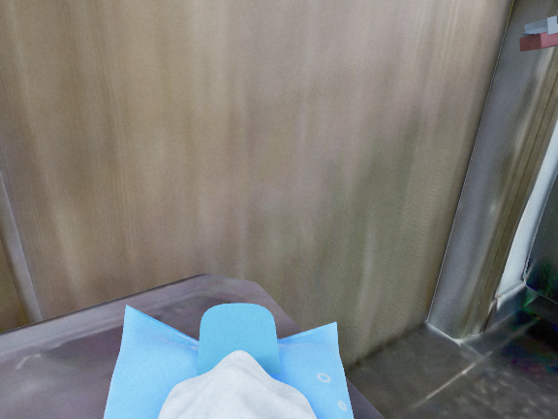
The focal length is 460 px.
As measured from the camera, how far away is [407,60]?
0.68 metres

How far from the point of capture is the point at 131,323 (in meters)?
0.22

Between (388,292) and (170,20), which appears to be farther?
(388,292)

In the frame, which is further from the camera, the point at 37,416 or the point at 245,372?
the point at 37,416

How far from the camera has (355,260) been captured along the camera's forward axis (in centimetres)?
80.4

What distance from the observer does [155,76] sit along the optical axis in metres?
0.46

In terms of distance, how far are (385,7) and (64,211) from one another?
46.4cm

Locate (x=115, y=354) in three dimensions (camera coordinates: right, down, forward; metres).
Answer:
(-0.092, 0.082, 0.251)

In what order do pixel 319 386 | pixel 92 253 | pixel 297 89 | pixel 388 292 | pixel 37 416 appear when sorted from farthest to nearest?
pixel 388 292 > pixel 297 89 > pixel 92 253 > pixel 37 416 > pixel 319 386

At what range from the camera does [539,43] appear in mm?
129

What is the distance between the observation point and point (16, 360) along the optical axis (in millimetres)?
242

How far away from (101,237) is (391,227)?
20.60 inches

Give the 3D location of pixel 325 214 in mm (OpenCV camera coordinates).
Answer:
(70, 9, 706)

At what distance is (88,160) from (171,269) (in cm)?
17.7

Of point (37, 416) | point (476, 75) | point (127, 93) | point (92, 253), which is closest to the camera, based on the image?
point (37, 416)

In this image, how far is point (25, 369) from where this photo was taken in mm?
237

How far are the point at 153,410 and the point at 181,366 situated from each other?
20 mm

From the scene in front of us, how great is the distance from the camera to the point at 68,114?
41.7 cm

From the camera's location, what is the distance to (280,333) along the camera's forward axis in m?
0.27

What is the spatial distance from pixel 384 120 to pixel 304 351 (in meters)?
0.56

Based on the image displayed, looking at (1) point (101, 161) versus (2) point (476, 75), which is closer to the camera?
(1) point (101, 161)

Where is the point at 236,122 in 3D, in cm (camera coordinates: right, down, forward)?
(-4.9, -9.9, 53.9)
